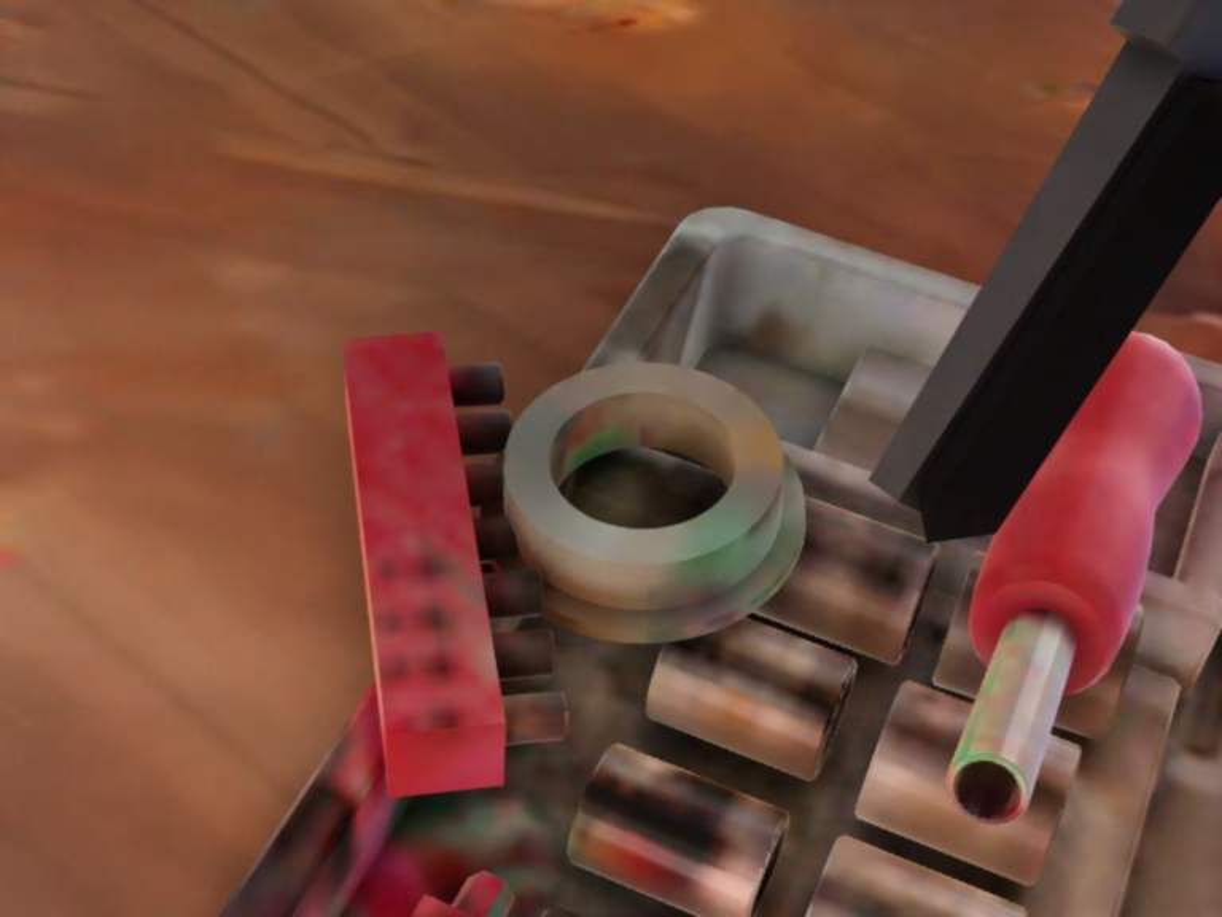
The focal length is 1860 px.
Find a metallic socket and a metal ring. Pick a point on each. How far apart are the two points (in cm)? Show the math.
Metallic socket: pixel (745, 675), depth ≈ 22.2 cm
Metal ring: pixel (724, 588), depth ≈ 22.3 cm
Gap across the image ≈ 1.1 cm
Depth gap = 22.3 - 22.2 = 0.1 cm
Distance = sqrt(gap across the image^2 + depth gap^2) = sqrt(1.1^2 + 0.1^2) = 1.1 cm
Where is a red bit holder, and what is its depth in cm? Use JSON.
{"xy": [425, 589], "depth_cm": 21.5}
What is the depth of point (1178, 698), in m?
0.25
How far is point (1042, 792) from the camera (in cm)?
21.1
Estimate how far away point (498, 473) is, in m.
0.23
